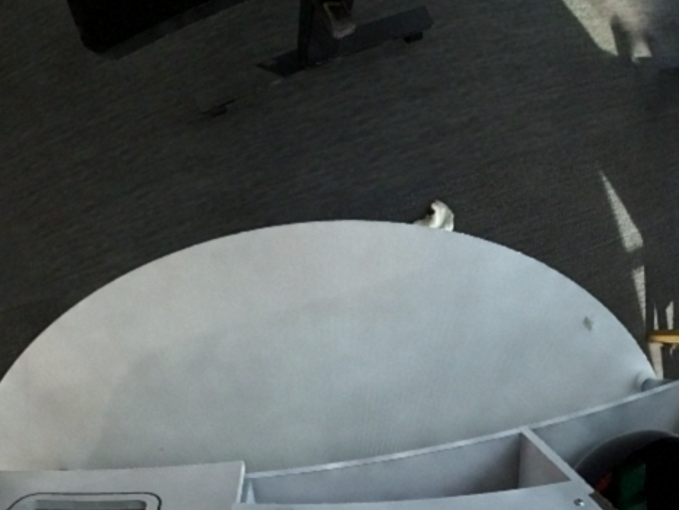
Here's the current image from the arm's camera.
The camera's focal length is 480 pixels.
Along the viewing direction, how far away is the spot at (229,477)? (in centimetres) Tell me briefly.
That's 34.6 centimetres.
From the camera's point of view, is the orange-brown wooden furniture at (669,335) more than 93 centimetres away?
yes
Is the spot at (395,31) set back farther from the camera than the spot at (619,427)?
yes
depth of the spot at (631,469) relative to the spot at (510,499), how much more
(in centimetres) Tell me briefly.
The spot at (631,469) is farther by 11.2 centimetres.
